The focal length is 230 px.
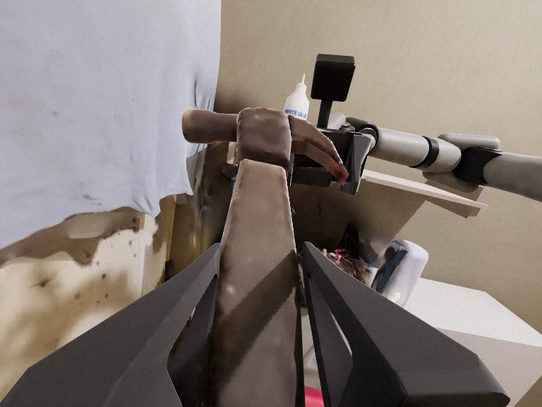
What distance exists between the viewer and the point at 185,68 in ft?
1.707

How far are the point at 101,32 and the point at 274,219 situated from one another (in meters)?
0.367

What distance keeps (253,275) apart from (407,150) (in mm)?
430

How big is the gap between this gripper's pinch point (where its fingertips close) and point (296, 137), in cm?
8.4

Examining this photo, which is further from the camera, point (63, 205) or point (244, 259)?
point (63, 205)

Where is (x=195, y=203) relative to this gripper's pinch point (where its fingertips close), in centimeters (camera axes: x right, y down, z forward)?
(-31.3, -2.6, 84.5)

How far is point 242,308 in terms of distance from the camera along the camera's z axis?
3.83 inches

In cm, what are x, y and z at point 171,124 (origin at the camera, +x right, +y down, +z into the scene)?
(-21.4, -16.9, 48.7)

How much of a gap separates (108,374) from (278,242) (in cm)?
8.2

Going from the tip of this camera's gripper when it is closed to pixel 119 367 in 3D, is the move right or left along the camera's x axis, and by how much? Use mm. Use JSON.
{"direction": "left", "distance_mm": 23}

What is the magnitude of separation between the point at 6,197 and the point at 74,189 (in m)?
0.064

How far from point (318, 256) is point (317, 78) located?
8.82 inches

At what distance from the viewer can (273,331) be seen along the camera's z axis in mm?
94

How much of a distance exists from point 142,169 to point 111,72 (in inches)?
6.23

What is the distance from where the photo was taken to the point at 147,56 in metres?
0.379

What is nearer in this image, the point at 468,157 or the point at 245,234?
the point at 245,234

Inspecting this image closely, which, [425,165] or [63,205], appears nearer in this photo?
[63,205]

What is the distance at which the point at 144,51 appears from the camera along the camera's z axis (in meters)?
0.370

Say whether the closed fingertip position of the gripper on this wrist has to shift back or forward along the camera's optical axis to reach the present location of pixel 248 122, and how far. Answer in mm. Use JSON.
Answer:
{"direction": "forward", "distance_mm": 40}

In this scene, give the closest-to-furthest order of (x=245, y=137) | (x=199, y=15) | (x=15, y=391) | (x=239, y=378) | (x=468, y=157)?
(x=15, y=391), (x=239, y=378), (x=245, y=137), (x=468, y=157), (x=199, y=15)

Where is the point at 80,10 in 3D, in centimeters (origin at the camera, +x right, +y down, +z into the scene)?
(-22.5, -22.8, 26.9)

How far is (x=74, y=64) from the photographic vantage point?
281 mm

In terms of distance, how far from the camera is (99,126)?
33.1 centimetres

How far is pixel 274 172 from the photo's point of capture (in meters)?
0.136

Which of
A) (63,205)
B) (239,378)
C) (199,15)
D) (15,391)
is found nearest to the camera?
(15,391)

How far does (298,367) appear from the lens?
3.52 inches

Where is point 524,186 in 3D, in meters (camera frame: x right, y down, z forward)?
(0.424, -0.028, 0.381)
